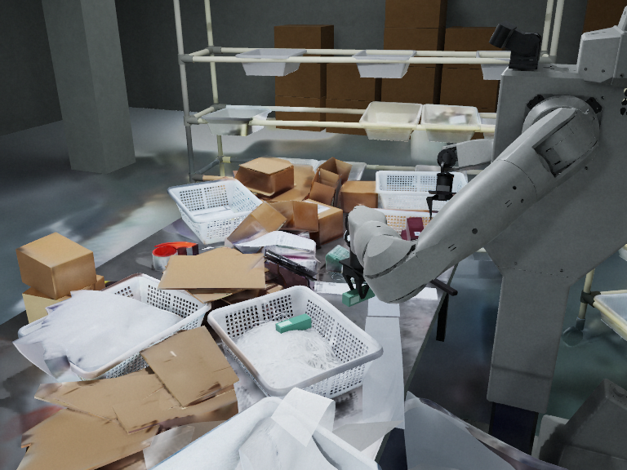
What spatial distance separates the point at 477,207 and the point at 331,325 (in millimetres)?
625

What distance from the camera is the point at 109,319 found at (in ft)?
4.782

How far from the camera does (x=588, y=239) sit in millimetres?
1332

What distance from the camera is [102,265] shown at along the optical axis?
207.3 cm

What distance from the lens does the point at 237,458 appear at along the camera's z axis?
3.715 feet

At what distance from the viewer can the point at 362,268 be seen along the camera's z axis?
5.078 ft

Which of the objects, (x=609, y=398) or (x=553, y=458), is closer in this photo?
(x=609, y=398)

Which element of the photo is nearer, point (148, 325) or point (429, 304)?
point (148, 325)

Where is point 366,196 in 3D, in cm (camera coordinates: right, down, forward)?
(22.7, -16.8, 249.8)

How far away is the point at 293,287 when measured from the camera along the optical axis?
1665 mm

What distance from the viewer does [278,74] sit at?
3218 millimetres

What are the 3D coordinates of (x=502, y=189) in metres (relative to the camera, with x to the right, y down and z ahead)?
(0.348, -0.084, 1.066)

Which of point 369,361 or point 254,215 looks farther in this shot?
point 254,215

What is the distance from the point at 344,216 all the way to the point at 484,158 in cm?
71.8

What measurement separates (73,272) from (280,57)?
1909mm

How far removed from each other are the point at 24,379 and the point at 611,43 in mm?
1552

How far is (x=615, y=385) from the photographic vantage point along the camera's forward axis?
1.563 metres
